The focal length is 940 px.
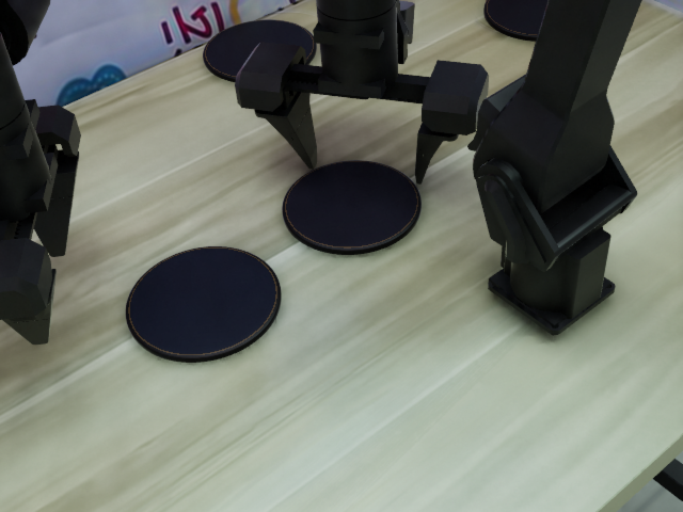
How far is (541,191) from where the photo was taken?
1.852ft

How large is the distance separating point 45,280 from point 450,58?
48.8 centimetres

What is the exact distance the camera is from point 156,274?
0.697 metres

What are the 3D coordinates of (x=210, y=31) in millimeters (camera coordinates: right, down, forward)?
(-133, -228, 953)

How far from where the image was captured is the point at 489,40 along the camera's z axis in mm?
916

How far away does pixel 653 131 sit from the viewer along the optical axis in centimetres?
79.5

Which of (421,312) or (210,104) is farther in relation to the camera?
(210,104)

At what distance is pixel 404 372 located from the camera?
0.623 m

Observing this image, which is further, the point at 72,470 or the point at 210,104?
the point at 210,104

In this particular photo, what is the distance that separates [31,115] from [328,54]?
0.217m

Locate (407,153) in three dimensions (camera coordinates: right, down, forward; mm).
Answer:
(56, -87, 795)

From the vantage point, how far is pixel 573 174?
58.0cm

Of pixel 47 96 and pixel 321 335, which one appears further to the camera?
pixel 47 96

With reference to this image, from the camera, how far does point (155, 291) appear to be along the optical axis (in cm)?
68.4

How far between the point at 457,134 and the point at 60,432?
1.133 feet

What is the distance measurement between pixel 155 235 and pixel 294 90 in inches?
6.21

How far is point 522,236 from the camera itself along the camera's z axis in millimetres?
583

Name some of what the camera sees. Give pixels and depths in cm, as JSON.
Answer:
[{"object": "black round coaster", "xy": [179, 307], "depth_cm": 67.1}]
